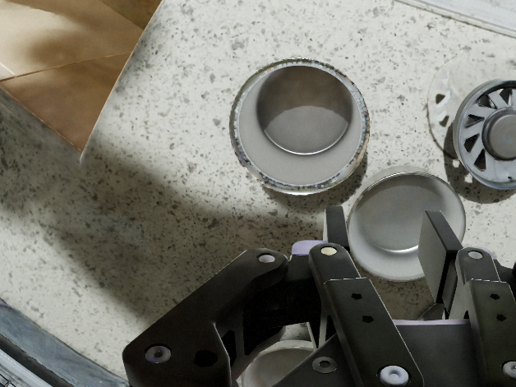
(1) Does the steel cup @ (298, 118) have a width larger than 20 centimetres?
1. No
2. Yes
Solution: 1. No
